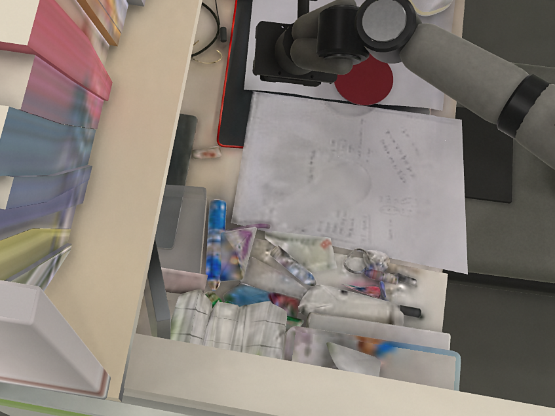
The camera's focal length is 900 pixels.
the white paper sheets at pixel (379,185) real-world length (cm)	31.5
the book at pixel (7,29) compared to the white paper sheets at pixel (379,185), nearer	book
